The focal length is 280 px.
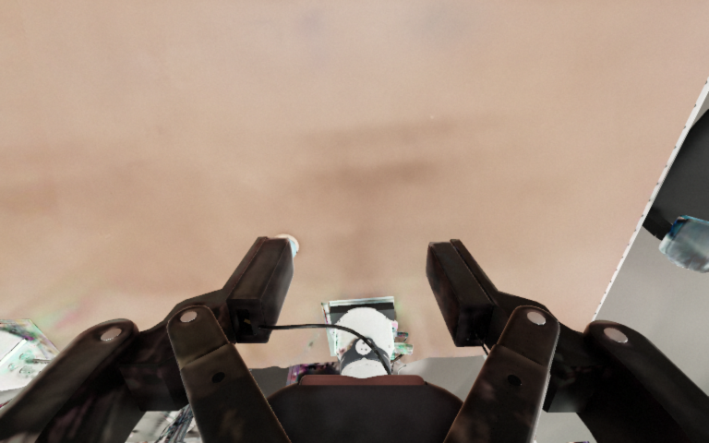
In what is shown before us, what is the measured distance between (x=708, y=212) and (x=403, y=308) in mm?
1132

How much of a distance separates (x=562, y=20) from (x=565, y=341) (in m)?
0.597

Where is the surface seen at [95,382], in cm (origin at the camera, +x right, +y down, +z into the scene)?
(-6.1, 3.8, 6.5)

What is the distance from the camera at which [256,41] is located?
1.527ft

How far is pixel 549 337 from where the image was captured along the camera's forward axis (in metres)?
0.074

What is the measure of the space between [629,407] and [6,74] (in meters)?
0.852

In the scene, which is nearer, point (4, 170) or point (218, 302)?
point (218, 302)

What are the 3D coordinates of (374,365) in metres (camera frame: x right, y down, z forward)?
(0.043, 0.312, 0.598)

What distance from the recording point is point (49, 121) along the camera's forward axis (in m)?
0.524

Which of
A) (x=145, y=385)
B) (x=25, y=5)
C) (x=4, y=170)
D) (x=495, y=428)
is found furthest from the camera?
(x=4, y=170)

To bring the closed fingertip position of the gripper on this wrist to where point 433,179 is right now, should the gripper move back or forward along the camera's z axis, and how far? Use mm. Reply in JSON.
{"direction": "forward", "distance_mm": 437}

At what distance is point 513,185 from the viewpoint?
0.596m

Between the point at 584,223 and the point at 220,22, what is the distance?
0.845 metres

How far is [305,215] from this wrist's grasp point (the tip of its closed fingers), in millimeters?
489

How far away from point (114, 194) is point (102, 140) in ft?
0.378

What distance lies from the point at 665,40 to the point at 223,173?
0.834 metres

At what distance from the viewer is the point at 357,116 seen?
1.722 ft

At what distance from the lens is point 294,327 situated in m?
0.092

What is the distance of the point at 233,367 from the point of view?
0.202ft

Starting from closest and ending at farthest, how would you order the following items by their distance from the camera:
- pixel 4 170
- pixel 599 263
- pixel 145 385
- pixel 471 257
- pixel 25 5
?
pixel 145 385, pixel 471 257, pixel 25 5, pixel 4 170, pixel 599 263

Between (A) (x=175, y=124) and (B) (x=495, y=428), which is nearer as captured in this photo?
(B) (x=495, y=428)

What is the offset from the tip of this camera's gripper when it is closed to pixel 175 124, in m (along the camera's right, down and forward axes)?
(-0.344, -0.198, 0.378)

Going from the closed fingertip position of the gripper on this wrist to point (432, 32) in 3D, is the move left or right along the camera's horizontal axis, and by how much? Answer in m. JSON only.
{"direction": "right", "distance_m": 0.127}

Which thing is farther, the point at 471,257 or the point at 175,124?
the point at 175,124

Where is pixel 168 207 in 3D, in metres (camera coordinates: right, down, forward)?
(-0.411, -0.032, 0.611)

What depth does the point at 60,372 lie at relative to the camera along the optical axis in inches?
2.52

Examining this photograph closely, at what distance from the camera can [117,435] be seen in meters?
0.071
